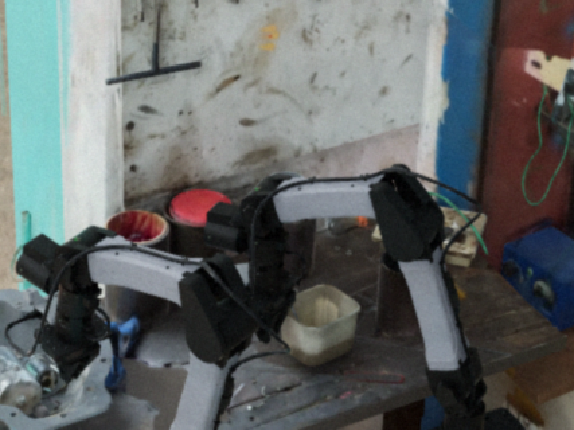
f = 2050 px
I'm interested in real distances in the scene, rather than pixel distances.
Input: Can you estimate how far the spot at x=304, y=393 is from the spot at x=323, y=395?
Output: Around 0.03 m.
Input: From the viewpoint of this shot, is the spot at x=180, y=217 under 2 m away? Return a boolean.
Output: false
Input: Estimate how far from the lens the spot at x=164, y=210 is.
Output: About 3.50 m from the camera.
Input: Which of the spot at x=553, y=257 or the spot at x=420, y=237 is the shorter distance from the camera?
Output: Pretty sure it's the spot at x=420, y=237.
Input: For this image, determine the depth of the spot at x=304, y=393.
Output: Looks like 3.35 m.
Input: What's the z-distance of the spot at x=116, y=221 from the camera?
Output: Estimated at 3.48 m.
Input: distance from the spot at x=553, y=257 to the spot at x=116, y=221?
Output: I'd say 0.92 m.
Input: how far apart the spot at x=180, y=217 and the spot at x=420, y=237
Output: I'd say 0.56 m.
